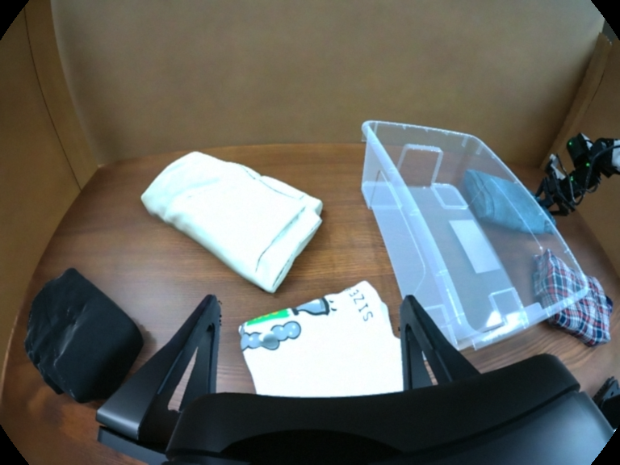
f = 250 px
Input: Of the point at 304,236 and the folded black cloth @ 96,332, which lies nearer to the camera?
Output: That's the folded black cloth @ 96,332.
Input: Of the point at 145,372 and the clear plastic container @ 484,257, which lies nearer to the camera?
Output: That's the point at 145,372.
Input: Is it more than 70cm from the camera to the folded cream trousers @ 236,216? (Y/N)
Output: N
